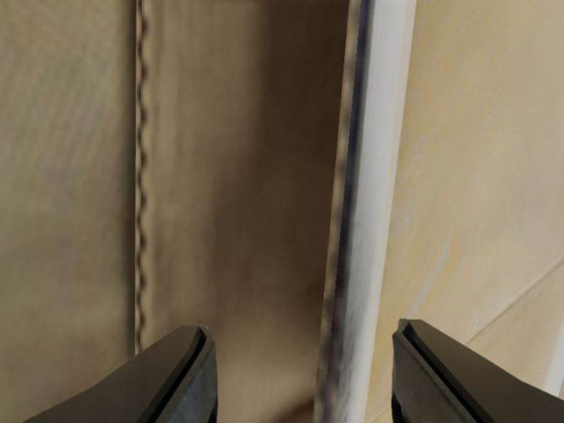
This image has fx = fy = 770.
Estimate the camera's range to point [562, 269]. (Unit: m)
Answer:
The depth is 0.336 metres.
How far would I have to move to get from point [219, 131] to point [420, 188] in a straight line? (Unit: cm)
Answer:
6.3 centimetres or so.
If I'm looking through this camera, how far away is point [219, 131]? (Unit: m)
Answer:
About 0.134 metres.
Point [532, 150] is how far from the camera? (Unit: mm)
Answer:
Its depth is about 254 millimetres.
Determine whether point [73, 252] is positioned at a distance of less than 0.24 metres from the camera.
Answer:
Yep
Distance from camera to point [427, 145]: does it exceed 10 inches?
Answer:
Nope
